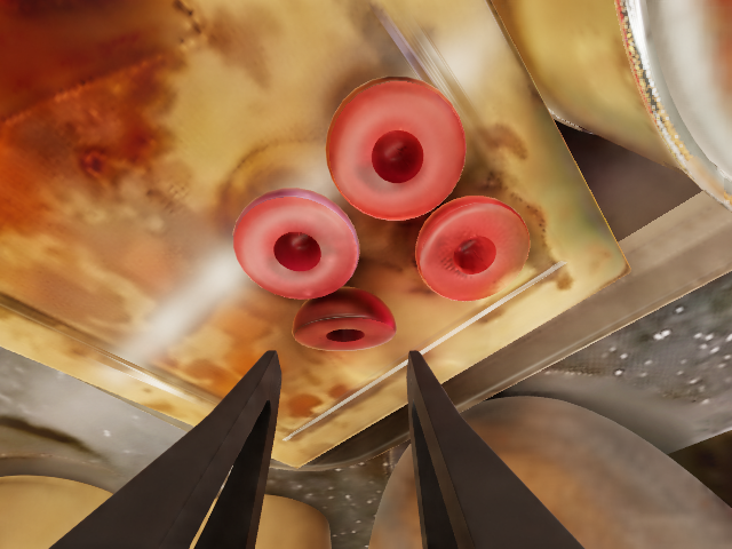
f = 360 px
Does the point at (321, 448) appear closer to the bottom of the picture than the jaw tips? yes
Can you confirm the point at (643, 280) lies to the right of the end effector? yes
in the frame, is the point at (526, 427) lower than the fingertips yes
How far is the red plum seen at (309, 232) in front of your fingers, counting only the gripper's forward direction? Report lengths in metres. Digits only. 0.007
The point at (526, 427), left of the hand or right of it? right
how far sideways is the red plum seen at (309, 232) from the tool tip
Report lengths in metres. 0.008 to the left
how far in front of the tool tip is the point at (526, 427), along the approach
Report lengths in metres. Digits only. 0.012
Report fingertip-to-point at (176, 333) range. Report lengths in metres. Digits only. 0.067
